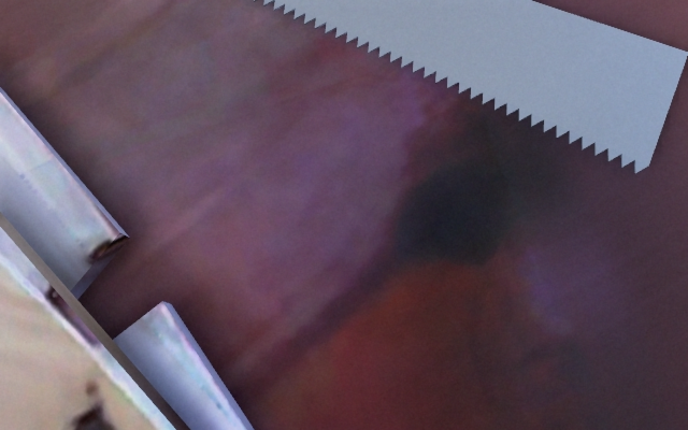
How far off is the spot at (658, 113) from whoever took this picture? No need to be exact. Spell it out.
Eighteen centimetres
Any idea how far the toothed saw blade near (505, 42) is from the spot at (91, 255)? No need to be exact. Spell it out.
Fifteen centimetres
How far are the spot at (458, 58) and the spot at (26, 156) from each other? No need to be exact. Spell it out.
Fifteen centimetres
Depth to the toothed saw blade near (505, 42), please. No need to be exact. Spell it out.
Twenty centimetres
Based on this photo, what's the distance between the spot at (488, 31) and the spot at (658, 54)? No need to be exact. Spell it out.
Five centimetres
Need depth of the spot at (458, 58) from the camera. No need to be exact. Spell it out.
Twenty centimetres
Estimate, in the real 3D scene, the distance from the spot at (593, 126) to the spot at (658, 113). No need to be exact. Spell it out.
Two centimetres
